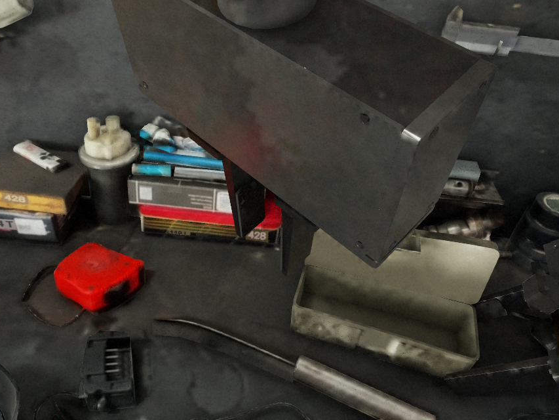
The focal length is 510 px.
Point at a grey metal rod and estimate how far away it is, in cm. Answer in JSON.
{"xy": [300, 370], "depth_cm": 45.2}
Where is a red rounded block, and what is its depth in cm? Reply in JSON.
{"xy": [107, 277], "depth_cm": 50.4}
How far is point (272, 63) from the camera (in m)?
0.178
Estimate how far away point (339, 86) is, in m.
0.163
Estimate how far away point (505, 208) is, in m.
0.625
